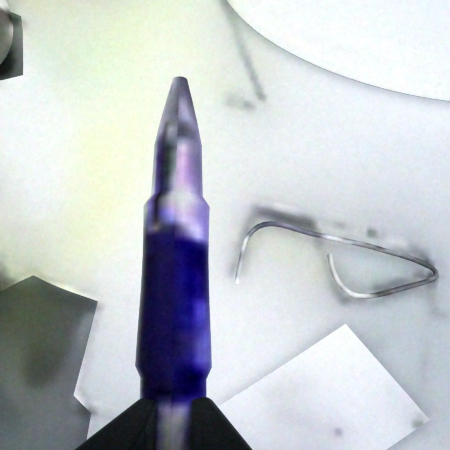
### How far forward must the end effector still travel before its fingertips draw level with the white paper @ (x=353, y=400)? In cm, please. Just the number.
13.1

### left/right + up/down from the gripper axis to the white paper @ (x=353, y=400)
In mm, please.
right by 79 and down by 82

